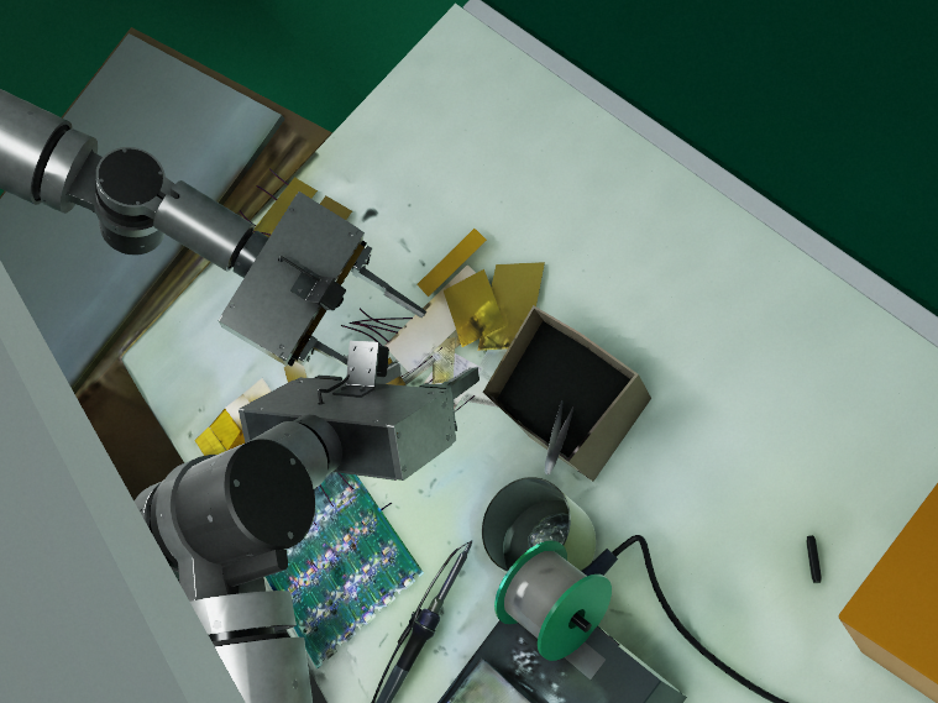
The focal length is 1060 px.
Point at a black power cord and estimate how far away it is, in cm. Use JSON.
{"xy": [606, 556], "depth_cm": 88.8}
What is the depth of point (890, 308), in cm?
89.8
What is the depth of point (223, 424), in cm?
119.5
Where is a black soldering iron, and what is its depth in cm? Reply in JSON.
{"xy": [424, 630], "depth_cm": 97.0}
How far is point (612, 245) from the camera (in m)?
1.058
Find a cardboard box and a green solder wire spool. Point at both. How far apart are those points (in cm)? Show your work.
Cardboard box: at (601, 386), depth ≈ 96.7 cm
Green solder wire spool: at (522, 592), depth ≈ 80.5 cm
Gap in the image plane ≈ 18.7 cm
Depth gap = 96.7 - 80.5 = 16.2 cm
Distance = sqrt(gap in the image plane^2 + depth gap^2) = sqrt(18.7^2 + 16.2^2) = 24.7 cm
